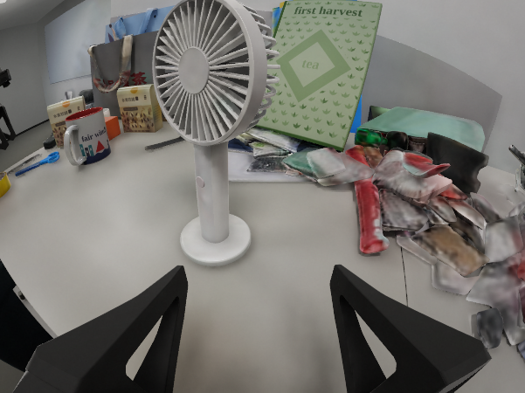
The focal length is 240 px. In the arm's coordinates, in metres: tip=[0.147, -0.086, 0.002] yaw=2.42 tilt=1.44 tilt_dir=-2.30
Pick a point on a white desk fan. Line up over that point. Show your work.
White desk fan: pixel (218, 112)
Where the gripper would land: (256, 338)
Gap right in the picture ≈ -0.025 m
Gap up in the picture ≈ 0.080 m
Picture right, in the arm's axes = (cos(yaw), sin(yaw)) = (cos(2.42), sin(2.42)) = (-0.751, 0.661)
Picture up, in the arm's axes = (-sin(yaw), cos(yaw)) = (-0.661, -0.751)
Move = gap right × picture right + gap up × picture up = -0.025 × (-0.751, 0.661) + 0.080 × (-0.661, -0.751) = (-0.034, -0.077) m
Goal = tip + move = (0.147, -0.086) + (-0.034, -0.077) = (0.113, -0.163) m
Distance to move = √((-0.034)² + (-0.077)²) = 0.084 m
Lined up before the move (within 0.02 m)? 0.084 ≥ 0.02, so no
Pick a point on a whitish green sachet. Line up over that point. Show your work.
Whitish green sachet: pixel (341, 168)
Where the gripper would land: (256, 338)
Gap right in the picture ≈ 0.116 m
Gap up in the picture ≈ 0.207 m
Picture right, in the arm's axes = (cos(yaw), sin(yaw)) = (cos(2.42), sin(2.42)) = (-0.751, 0.661)
Picture up, in the arm's axes = (-sin(yaw), cos(yaw)) = (-0.661, -0.751)
Move = gap right × picture right + gap up × picture up = 0.116 × (-0.751, 0.661) + 0.207 × (-0.661, -0.751) = (-0.224, -0.079) m
Goal = tip + move = (0.147, -0.086) + (-0.224, -0.079) = (-0.077, -0.165) m
Distance to move = √((-0.224)² + (-0.079)²) = 0.238 m
Lined up before the move (within 0.02 m)? 0.238 ≥ 0.02, so no
